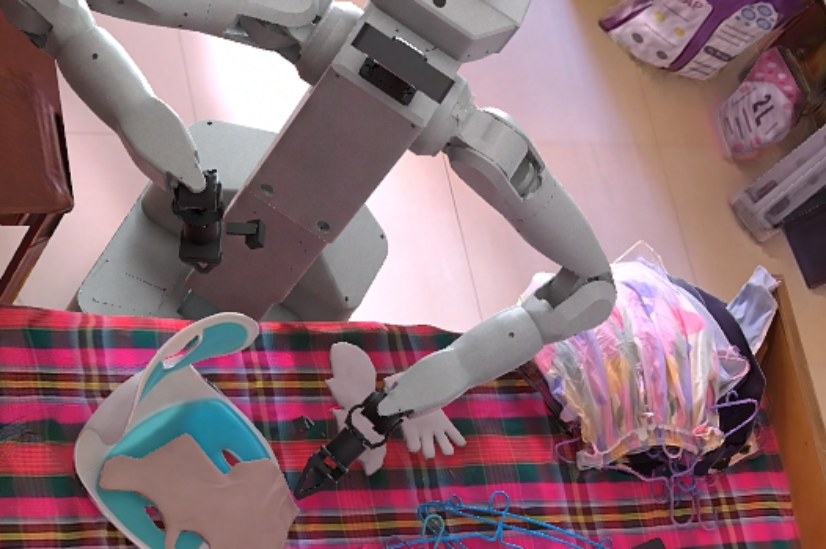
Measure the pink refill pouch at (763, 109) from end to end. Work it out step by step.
Physical span ≈ 26.9 cm
Endpoints: (730, 152), (799, 64)
Span in pixels = √((799 - 730)² + (152 - 64)²) = 112 px
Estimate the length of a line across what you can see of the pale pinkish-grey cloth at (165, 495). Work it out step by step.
Physical span ≈ 36.1 cm
Endpoints: (99, 475), (287, 532)
Span in pixels = √((287 - 99)² + (532 - 475)²) = 196 px
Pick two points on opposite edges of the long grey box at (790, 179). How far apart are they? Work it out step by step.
Physical span ≈ 11.2 cm
Endpoints: (777, 164), (807, 200)
Span in pixels = √((807 - 777)² + (200 - 164)²) = 47 px
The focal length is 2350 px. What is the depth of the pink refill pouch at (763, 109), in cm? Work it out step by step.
Depth = focal length · physical span / span in pixels = 2350 · 26.9 / 112 = 564.4 cm
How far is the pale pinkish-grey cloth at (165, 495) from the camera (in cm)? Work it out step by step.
Depth = focal length · physical span / span in pixels = 2350 · 36.1 / 196 = 432.8 cm
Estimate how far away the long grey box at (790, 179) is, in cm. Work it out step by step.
Depth = focal length · physical span / span in pixels = 2350 · 11.2 / 47 = 560.0 cm
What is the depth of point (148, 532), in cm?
414.0
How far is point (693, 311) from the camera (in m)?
4.662
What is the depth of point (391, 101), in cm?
386.4
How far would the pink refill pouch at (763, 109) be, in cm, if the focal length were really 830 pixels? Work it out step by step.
Depth = focal length · physical span / span in pixels = 830 · 26.9 / 112 = 199.3 cm
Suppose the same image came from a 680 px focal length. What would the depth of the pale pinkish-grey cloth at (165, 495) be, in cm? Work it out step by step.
Depth = focal length · physical span / span in pixels = 680 · 36.1 / 196 = 125.2 cm
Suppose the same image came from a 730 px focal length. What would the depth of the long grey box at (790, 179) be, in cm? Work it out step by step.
Depth = focal length · physical span / span in pixels = 730 · 11.2 / 47 = 174.0 cm
